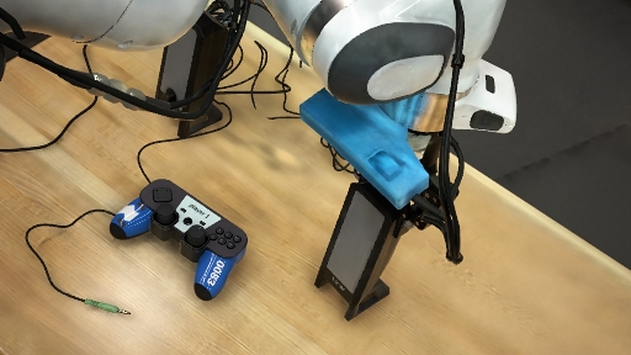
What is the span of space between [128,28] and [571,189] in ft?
7.31

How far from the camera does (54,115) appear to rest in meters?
1.23

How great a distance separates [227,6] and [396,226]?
51.8 cm

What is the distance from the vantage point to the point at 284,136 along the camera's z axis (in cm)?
127.1

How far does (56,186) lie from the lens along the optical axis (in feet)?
3.80

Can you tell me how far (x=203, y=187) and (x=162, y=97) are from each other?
0.13m

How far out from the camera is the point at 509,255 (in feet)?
3.93

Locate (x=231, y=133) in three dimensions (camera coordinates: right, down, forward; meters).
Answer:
(-0.109, -0.057, 1.259)

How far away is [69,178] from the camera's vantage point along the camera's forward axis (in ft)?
3.84

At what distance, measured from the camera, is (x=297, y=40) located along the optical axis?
79.6cm

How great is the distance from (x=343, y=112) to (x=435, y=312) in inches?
13.65

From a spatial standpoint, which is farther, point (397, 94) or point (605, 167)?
point (605, 167)

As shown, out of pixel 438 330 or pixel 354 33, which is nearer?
pixel 354 33

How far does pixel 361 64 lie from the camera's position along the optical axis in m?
0.75

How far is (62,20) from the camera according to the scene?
1.883 ft

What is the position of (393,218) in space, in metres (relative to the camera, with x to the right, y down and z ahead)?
(0.080, 0.042, 0.991)

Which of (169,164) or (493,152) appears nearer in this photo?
(169,164)
